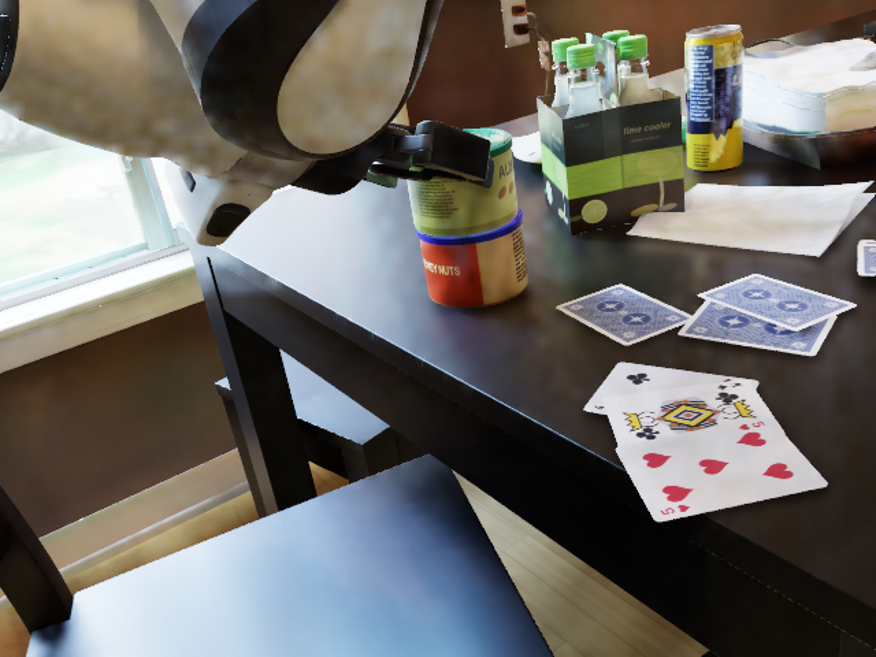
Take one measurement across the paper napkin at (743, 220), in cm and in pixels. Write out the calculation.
True span ≈ 18.0 cm
Opposite edges: (638, 221), (852, 219)
Span in the image = √((852 − 638)² + (221 − 219)²) = 214 px
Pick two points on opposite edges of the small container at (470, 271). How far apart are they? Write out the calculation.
True span ≈ 8.2 cm
Opposite edges: (425, 277), (525, 263)
Span in the image = √((525 − 425)² + (277 − 263)²) = 101 px
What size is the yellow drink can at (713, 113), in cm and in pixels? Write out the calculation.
True span ≈ 15.0 cm
Opposite edges: (713, 26), (713, 173)
Span in the image = 173 − 26 = 147 px
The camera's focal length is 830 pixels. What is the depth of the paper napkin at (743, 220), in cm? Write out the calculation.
Depth = focal length × true span / span in the image = 830 × 18.0 / 214 = 69.8 cm
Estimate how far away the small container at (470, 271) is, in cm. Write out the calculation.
Depth = focal length × true span / span in the image = 830 × 8.2 / 101 = 67.4 cm
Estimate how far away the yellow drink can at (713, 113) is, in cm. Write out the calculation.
Depth = focal length × true span / span in the image = 830 × 15.0 / 147 = 84.7 cm
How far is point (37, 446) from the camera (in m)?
1.556
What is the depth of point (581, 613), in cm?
134.6
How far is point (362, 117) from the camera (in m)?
0.344
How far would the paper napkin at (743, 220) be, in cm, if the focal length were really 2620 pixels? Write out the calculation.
Depth = focal length × true span / span in the image = 2620 × 18.0 / 214 = 220.4 cm
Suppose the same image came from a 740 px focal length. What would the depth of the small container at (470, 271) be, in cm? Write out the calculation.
Depth = focal length × true span / span in the image = 740 × 8.2 / 101 = 60.1 cm
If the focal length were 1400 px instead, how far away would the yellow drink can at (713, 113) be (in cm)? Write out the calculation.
Depth = focal length × true span / span in the image = 1400 × 15.0 / 147 = 142.9 cm
